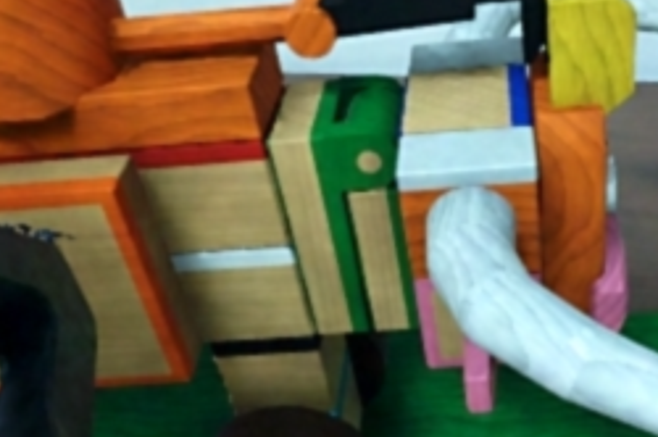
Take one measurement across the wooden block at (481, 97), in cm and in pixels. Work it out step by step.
True size: about 3.1 cm
Opposite edges: (402, 103), (528, 95)
Size in pixels = sqrt((528 - 402)^2 + (103 - 95)^2) = 126 px
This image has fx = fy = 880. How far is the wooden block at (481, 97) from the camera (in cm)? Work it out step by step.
Depth = focal length * true size / size in pixels = 880 * 3.1 / 126 = 21.7 cm
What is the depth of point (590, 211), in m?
0.21
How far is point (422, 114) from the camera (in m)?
0.21
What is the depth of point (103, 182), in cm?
20.0
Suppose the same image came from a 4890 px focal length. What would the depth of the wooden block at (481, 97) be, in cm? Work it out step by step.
Depth = focal length * true size / size in pixels = 4890 * 3.1 / 126 = 120.3 cm
